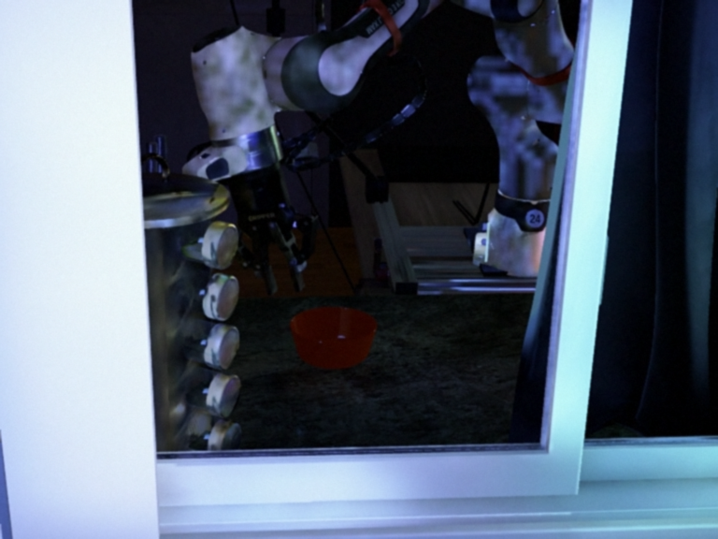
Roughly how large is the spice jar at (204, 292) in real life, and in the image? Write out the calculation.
Physical size ≈ 5.9 cm
Opposite edges: (182, 287), (237, 300)
Size in pixels = sqrt((237 - 182)^2 + (300 - 287)^2) = 57 px
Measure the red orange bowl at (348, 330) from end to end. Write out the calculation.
Physical size ≈ 10.8 cm
Opposite edges: (293, 337), (373, 337)
Size in pixels = 373 - 293 = 80 px
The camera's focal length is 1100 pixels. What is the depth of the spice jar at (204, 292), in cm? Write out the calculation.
Distance = focal length * physical size / size in pixels = 1100 * 5.9 / 57 = 113.9 cm
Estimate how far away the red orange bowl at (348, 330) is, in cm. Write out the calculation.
Distance = focal length * physical size / size in pixels = 1100 * 10.8 / 80 = 148.5 cm
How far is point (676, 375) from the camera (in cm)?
122.3
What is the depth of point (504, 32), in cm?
179.2
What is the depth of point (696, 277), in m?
1.133
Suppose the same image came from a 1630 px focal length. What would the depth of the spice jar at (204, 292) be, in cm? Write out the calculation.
Distance = focal length * physical size / size in pixels = 1630 * 5.9 / 57 = 168.7 cm
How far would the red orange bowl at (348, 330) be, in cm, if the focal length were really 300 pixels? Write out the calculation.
Distance = focal length * physical size / size in pixels = 300 * 10.8 / 80 = 40.5 cm
